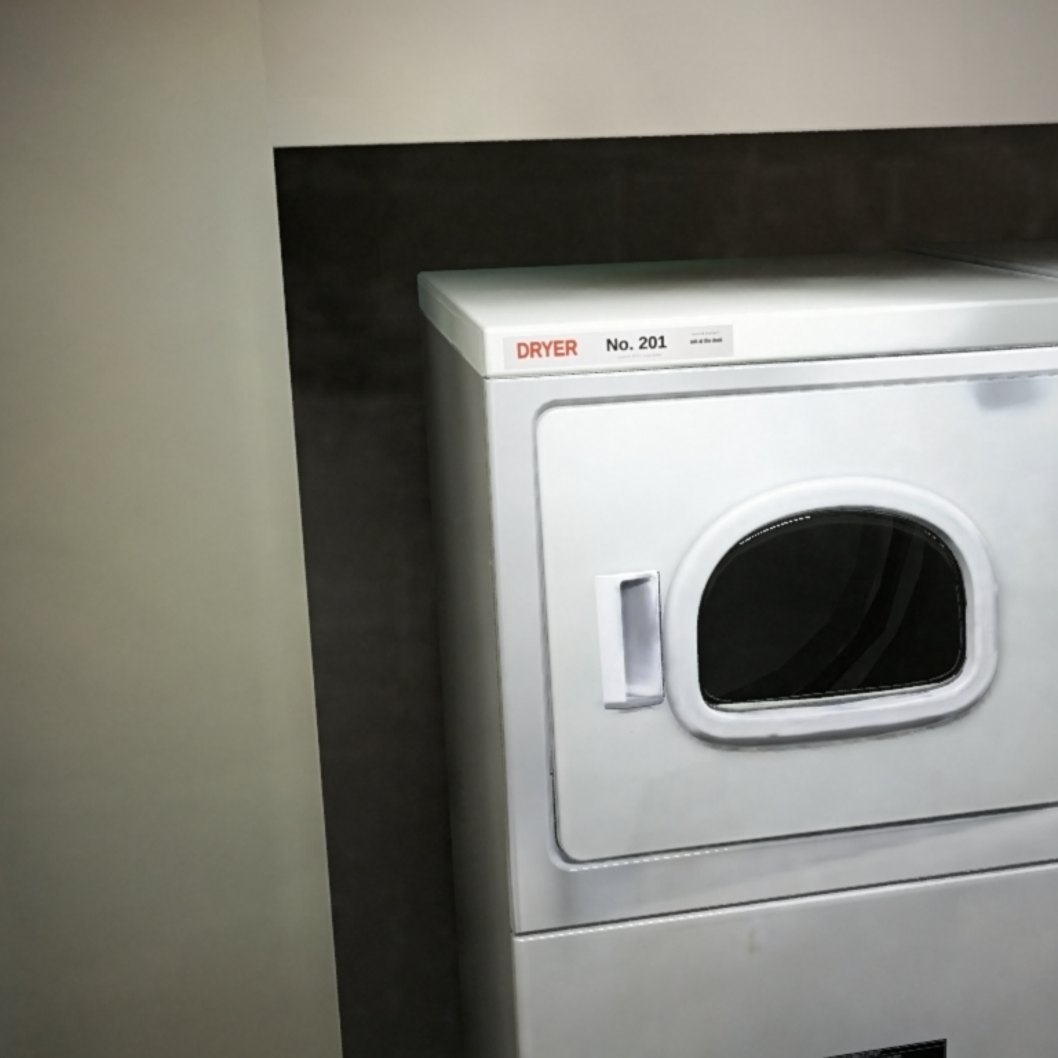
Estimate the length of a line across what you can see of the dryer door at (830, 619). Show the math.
True size: about 46.0 cm
Edge pixels: (815, 389), (844, 827)
Size in pixels = sqrt((844 - 815)^2 + (827 - 389)^2) = 439 px
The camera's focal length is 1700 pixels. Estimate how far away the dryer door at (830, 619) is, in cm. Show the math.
Distance from the camera = focal length * true size / size in pixels = 1700 * 46.0 / 439 = 178.1 cm
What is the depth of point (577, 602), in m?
1.647
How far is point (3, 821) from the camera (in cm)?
156.0
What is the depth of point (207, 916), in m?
1.628
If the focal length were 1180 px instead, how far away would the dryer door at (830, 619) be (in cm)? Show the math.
Distance from the camera = focal length * true size / size in pixels = 1180 * 46.0 / 439 = 123.6 cm
